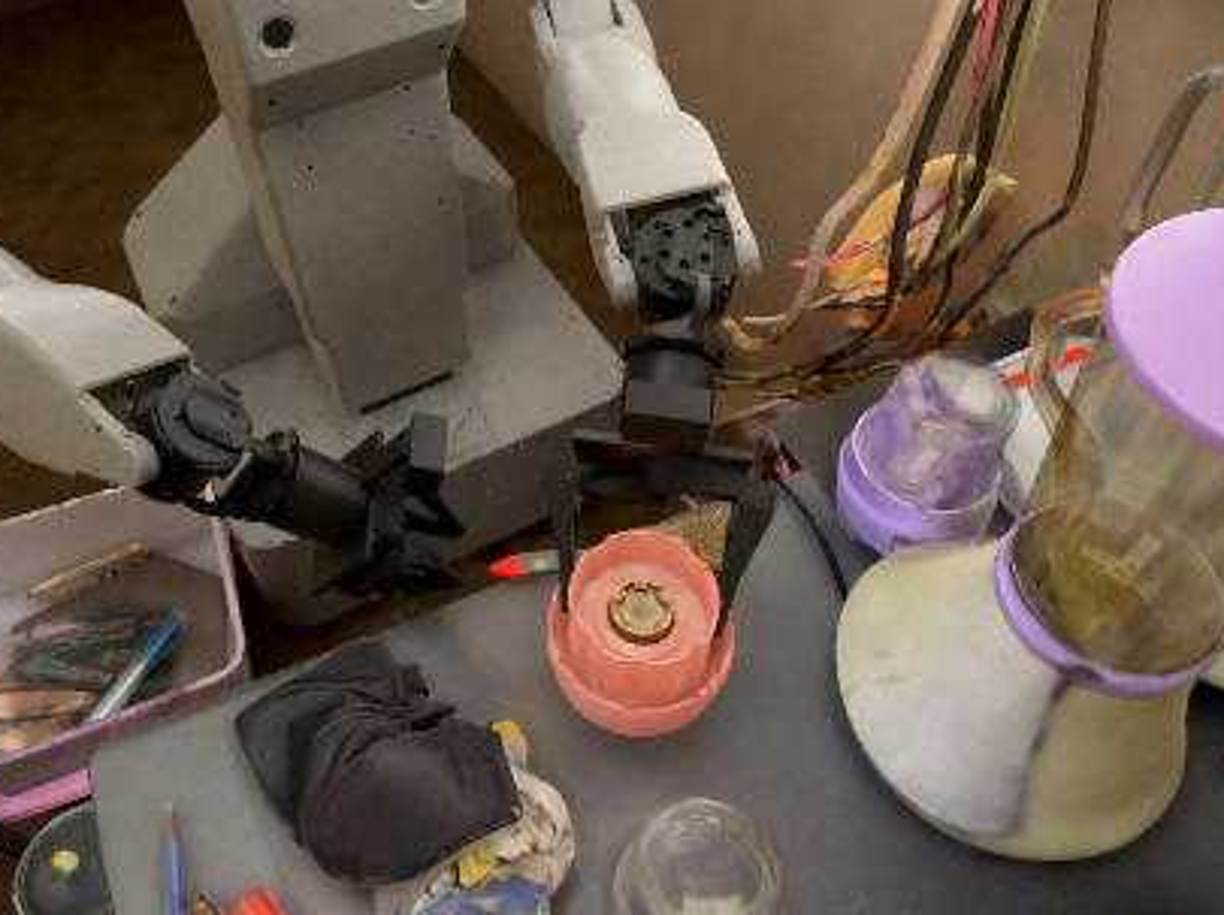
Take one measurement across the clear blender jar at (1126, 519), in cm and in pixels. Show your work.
Physical size: about 16.6 cm
Edges: (1024, 363), (1215, 655)
Size in the image = sqrt((1215 - 1024)^2 + (655 - 363)^2) = 349 px
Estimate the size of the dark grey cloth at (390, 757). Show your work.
Physical size: about 12.9 cm
Edges: (282, 827), (452, 719)
Size in the image = sqrt((452 - 282)^2 + (827 - 719)^2) = 201 px
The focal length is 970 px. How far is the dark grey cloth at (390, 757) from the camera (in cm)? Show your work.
Depth = focal length * physical size / size in the image = 970 * 12.9 / 201 = 62.3 cm
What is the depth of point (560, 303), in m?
1.254
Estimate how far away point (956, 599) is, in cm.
58.0
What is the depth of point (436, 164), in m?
0.933
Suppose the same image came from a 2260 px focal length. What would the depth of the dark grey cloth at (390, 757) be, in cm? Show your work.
Depth = focal length * physical size / size in the image = 2260 * 12.9 / 201 = 145.0 cm
